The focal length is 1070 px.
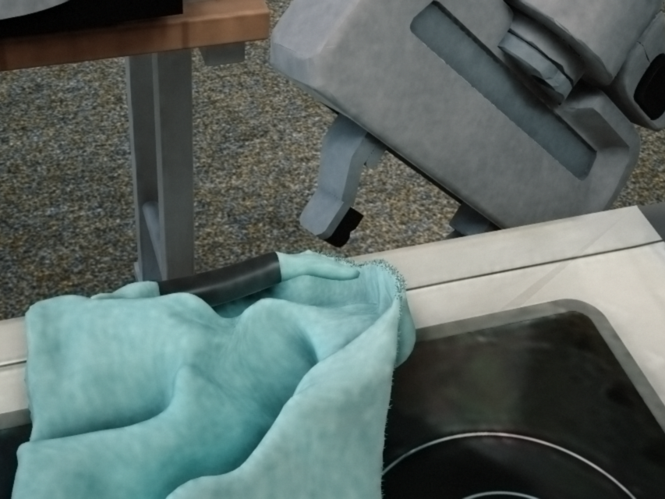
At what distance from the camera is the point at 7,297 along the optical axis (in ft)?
3.506

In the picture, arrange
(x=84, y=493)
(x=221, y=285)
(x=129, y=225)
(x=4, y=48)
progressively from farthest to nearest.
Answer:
(x=129, y=225) > (x=4, y=48) > (x=221, y=285) > (x=84, y=493)

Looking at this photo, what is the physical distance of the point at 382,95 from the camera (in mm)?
409

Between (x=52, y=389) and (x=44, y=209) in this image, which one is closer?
(x=52, y=389)

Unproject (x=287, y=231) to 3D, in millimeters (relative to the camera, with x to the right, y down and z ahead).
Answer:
(-49, -19, 1168)

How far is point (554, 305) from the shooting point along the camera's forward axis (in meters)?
0.401

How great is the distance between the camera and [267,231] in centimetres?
116.6

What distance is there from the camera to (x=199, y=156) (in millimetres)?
1244

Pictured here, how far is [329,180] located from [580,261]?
10.6 centimetres

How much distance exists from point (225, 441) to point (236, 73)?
1.079 meters

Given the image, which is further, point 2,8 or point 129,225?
point 129,225

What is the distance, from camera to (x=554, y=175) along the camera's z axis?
48.8 cm

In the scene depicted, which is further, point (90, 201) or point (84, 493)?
point (90, 201)

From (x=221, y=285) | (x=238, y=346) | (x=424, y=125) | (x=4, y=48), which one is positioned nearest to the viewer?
(x=238, y=346)

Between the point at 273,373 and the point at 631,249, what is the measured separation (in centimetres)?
16.8

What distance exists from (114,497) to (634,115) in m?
0.297

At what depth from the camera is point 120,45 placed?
52.9 centimetres

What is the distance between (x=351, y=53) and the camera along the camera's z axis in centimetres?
39.2

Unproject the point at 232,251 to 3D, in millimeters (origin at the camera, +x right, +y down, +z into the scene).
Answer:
(-107, 2, 1140)

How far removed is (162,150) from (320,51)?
1.364 ft

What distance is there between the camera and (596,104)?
1.536ft

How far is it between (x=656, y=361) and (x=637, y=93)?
0.136 metres

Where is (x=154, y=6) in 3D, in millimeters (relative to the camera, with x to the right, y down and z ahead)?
(-82, -112, 490)
